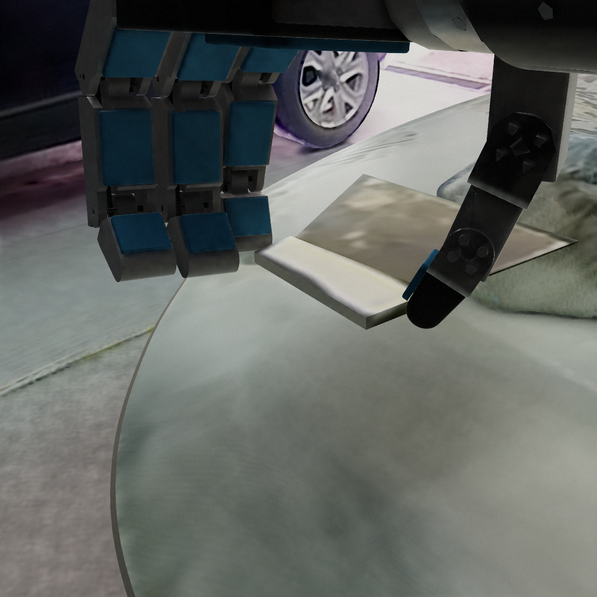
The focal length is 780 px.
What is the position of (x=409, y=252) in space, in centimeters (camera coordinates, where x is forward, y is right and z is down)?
(37.6, 5.3, -2.2)

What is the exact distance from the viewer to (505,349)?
1.466 ft

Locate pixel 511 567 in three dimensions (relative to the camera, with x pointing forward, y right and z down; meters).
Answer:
(0.322, 0.088, 0.111)

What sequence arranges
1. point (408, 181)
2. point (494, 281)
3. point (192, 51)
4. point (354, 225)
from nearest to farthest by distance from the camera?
1. point (192, 51)
2. point (354, 225)
3. point (494, 281)
4. point (408, 181)

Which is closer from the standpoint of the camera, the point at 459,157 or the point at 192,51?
the point at 192,51

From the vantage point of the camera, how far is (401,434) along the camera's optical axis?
1.299 feet

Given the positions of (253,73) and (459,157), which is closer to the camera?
(253,73)

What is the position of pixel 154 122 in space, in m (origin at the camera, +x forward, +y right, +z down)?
(0.337, -0.062, -0.076)

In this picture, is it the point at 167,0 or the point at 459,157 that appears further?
the point at 459,157

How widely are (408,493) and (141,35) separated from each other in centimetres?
23.0

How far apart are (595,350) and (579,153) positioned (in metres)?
0.125

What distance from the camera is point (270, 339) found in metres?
0.483

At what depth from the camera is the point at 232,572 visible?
35.3 centimetres

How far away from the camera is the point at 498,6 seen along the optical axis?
0.154 meters

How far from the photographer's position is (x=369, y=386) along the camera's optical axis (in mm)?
431

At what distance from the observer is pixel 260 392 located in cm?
43.8

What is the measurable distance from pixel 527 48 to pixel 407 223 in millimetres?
246

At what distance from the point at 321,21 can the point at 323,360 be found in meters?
0.291

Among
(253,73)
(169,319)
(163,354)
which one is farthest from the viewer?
(169,319)

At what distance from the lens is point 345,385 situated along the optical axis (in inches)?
17.10

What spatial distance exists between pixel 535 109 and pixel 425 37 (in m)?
0.086

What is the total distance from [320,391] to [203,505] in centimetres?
9.0

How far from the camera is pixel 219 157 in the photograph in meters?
0.353
